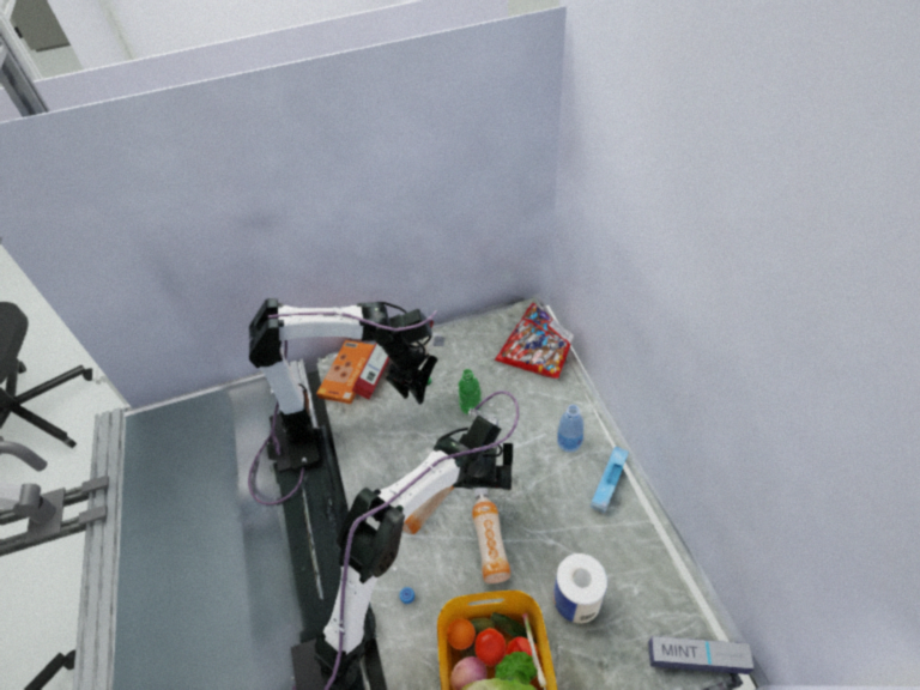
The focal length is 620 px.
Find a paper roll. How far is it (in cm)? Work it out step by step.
Position in the image: (570, 582)
Edge pixels: (573, 622), (587, 554)
Size in the image = sqrt((587 - 573)**2 + (622 - 554)**2) = 69 px
Real size ~ 15.0 cm
Distance = focal length * real size / size in the image = 620 * 15.0 / 69 = 134.8 cm
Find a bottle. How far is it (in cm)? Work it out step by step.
Position in the image: (490, 537)
Edge pixels: (480, 492), (498, 582)
Size in the image = sqrt((498 - 480)**2 + (582 - 492)**2) = 92 px
Real size ~ 20.6 cm
Distance = focal length * real size / size in the image = 620 * 20.6 / 92 = 138.8 cm
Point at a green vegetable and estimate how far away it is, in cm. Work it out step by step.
Position in the image: (510, 664)
Edge pixels: (499, 663), (537, 670)
Size in the image = sqrt((537 - 499)**2 + (670 - 663)**2) = 39 px
Real size ~ 7.4 cm
Distance = focal length * real size / size in the image = 620 * 7.4 / 39 = 117.6 cm
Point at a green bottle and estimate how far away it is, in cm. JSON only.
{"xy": [467, 380], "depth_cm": 158.4}
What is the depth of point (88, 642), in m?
1.38
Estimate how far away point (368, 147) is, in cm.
144.1
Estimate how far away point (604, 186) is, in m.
1.40
